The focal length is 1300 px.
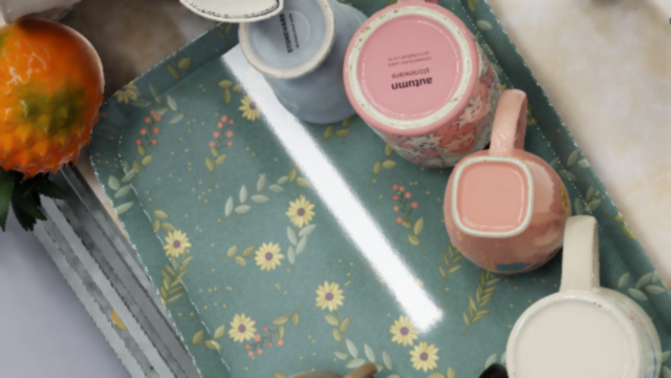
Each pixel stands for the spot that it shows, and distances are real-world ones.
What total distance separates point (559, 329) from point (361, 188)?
0.227 meters

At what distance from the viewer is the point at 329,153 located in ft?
3.053

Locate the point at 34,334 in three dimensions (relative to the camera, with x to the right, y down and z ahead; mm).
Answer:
(-213, 103, 919)

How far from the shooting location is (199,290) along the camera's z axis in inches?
37.29

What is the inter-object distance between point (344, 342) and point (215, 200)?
0.143m

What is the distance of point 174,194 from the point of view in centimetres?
96.2

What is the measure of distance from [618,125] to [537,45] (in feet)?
0.262

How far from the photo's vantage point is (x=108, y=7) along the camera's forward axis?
3.285 ft

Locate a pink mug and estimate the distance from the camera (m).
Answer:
(505, 201), 0.792 m

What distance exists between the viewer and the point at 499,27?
89.7 cm

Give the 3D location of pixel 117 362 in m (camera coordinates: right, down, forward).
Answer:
(-0.170, 0.135, 1.014)

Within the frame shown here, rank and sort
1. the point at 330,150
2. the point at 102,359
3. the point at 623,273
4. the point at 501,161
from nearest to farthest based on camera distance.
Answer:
the point at 501,161
the point at 623,273
the point at 330,150
the point at 102,359

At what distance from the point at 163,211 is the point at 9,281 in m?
0.122

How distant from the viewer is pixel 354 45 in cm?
81.1

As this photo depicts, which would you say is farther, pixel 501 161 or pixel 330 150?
pixel 330 150

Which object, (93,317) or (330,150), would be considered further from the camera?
(93,317)

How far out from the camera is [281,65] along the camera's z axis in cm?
84.9

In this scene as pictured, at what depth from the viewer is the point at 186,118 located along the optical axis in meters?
0.966
